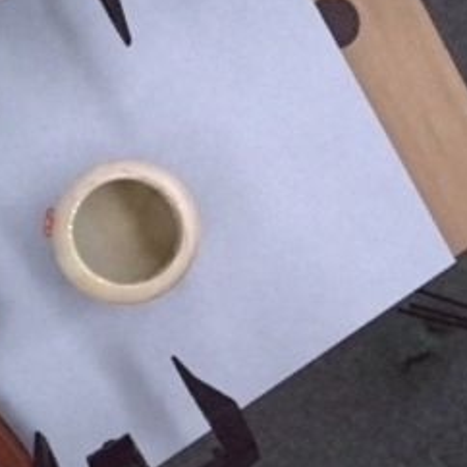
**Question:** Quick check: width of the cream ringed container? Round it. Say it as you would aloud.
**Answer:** ten centimetres

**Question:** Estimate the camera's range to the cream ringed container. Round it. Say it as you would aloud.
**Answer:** sixty centimetres

